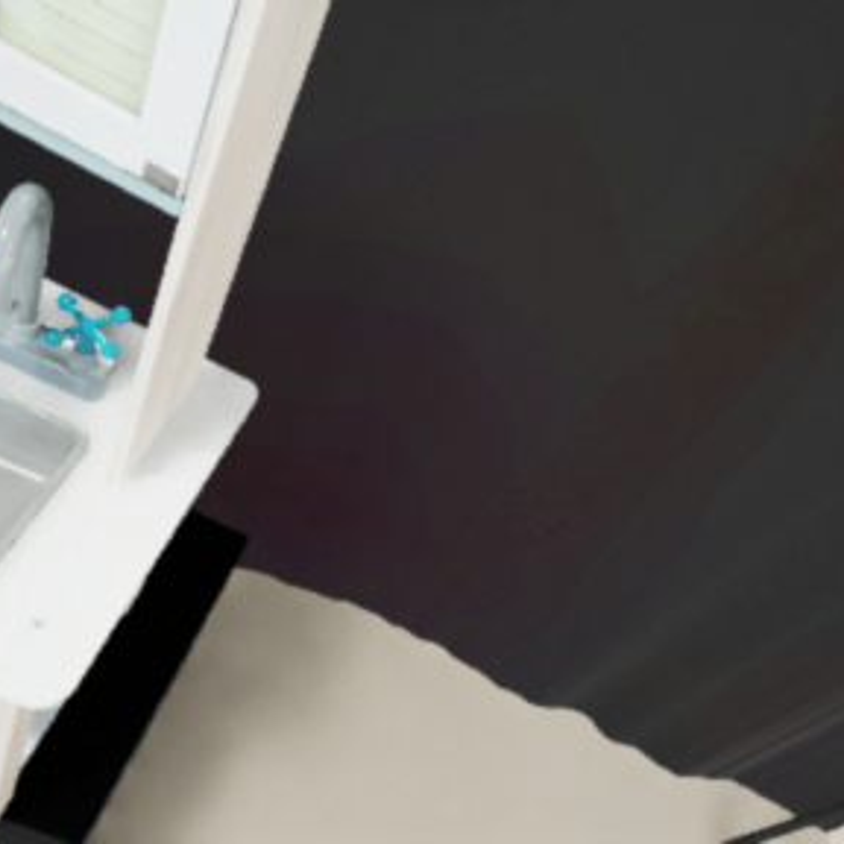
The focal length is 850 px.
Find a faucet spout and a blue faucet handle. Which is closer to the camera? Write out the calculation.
Faucet spout: pixel (24, 203), depth ≈ 48.3 cm
Blue faucet handle: pixel (121, 317), depth ≈ 60.0 cm
Compare the depths: 48.3 < 60.0
Closer to the camera: faucet spout
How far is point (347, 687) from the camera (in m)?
1.435
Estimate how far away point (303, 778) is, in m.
1.313
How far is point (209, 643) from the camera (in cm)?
136.8
